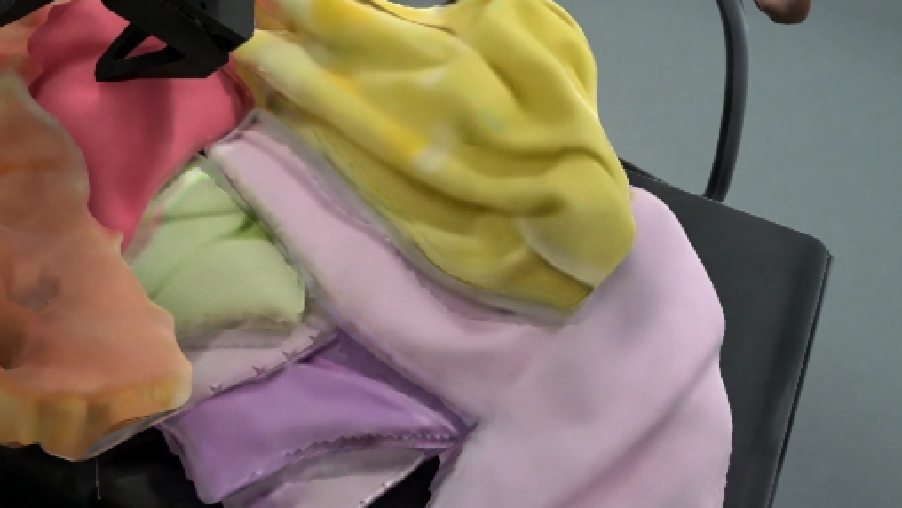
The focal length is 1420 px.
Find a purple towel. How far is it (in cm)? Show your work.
Position in the image: (279, 421)
Endpoints: (197, 493), (408, 380)
Size in the image = √((408 - 197)² + (493 - 380)²) = 239 px
True size ≈ 10.7 cm
Distance = focal length × true size / size in the image = 1420 × 10.7 / 239 = 63.6 cm
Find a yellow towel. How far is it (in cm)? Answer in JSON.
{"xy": [540, 219], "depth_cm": 64.0}
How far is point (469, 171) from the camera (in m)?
0.660
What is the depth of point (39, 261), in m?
0.610
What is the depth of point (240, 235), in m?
0.668
